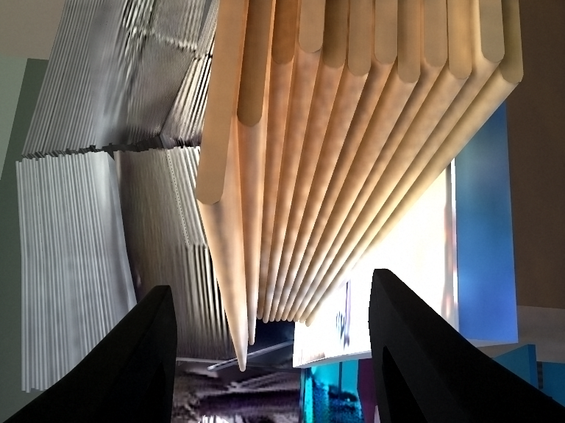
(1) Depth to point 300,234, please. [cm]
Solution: 25.7 cm
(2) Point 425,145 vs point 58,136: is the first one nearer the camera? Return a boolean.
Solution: True
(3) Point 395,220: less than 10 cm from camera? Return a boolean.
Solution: False
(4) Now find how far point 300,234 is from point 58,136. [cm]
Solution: 85.1 cm
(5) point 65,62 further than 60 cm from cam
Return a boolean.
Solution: True
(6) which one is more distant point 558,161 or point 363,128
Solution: Point 558,161
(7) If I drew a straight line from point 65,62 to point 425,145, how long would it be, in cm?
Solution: 100.3 cm
